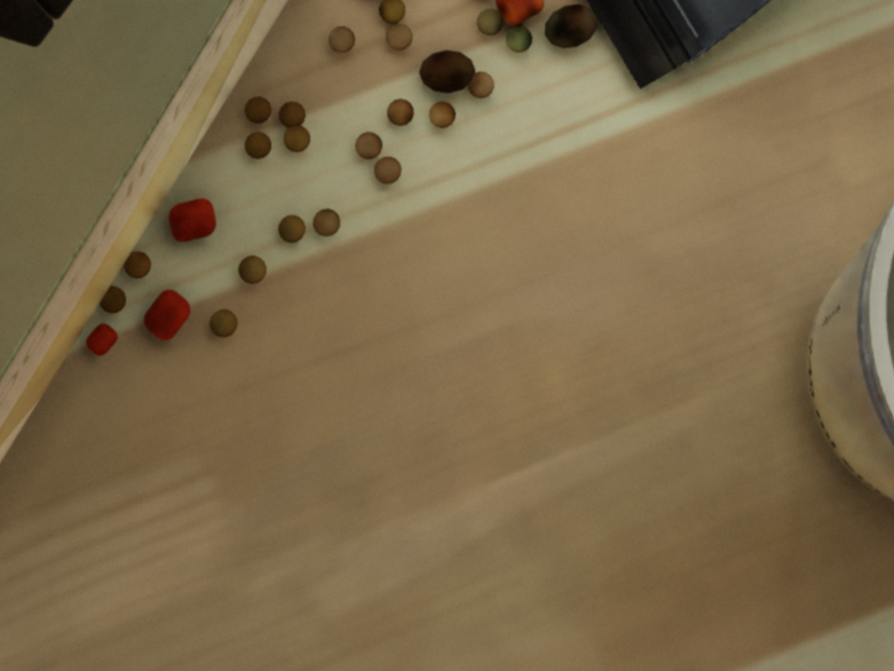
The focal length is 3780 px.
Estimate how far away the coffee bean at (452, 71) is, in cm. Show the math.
Actual size: about 1.1 cm
Opposite edges: (420, 67), (473, 75)
Size in the image = sqrt((473 - 420)^2 + (75 - 67)^2) = 54 px
Depth = focal length * actual size / size in the image = 3780 * 1.1 / 54 = 77.0 cm
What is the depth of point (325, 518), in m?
0.726
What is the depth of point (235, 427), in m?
0.728
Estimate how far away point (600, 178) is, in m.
0.740
